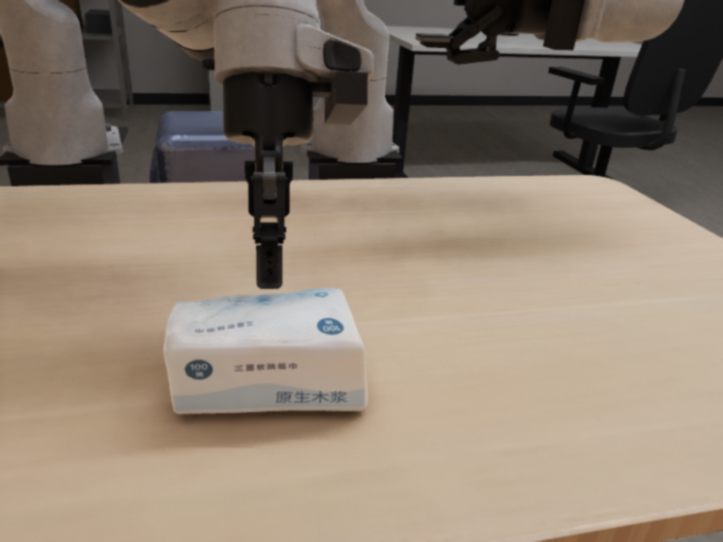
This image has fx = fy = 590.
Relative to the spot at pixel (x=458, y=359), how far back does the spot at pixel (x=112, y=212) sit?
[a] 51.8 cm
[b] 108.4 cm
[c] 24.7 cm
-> c
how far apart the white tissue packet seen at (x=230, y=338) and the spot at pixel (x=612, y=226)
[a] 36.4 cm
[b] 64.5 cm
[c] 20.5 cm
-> b
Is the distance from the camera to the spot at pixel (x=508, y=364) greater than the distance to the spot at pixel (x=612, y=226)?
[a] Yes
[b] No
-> b
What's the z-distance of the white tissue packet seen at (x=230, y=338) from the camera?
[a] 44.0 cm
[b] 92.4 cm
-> a
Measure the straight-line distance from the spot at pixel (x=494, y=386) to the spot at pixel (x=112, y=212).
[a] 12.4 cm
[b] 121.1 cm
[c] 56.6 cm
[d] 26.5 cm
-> c
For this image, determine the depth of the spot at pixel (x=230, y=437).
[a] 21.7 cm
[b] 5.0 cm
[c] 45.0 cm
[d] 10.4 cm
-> c
